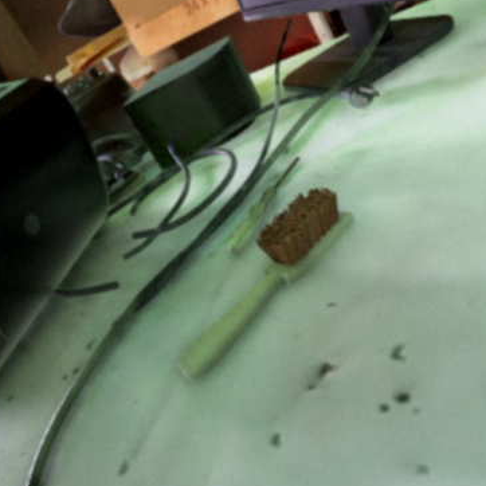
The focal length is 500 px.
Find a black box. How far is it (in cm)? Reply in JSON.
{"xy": [207, 106], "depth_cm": 59.1}
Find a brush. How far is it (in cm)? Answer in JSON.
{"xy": [294, 239], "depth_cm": 30.5}
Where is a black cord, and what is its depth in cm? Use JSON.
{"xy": [187, 218], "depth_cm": 46.5}
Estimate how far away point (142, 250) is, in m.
0.468
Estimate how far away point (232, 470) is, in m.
0.222
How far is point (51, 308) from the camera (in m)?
0.462
